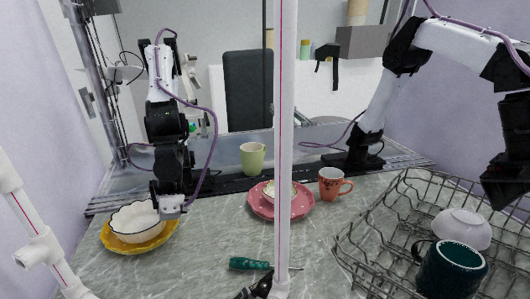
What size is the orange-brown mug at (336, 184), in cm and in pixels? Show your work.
Actual size ≈ 9.4 cm
Edges: (318, 184), (353, 184)
Size in the image = 353 − 318 = 35 px
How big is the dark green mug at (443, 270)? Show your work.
Actual size ≈ 11.5 cm
Edges: (430, 298), (458, 242)
Size in the image = √((458 − 430)² + (298 − 242)²) = 63 px
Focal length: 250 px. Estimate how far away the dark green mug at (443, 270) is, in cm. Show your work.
Distance from the camera = focal length × actual size ÷ size in the image = 250 × 11.5 ÷ 63 = 45.6 cm
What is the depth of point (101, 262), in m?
0.590
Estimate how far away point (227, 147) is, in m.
1.149
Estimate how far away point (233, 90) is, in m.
1.849
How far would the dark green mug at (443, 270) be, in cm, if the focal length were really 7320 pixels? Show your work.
Distance from the camera = focal length × actual size ÷ size in the image = 7320 × 11.5 ÷ 63 = 1336.2 cm
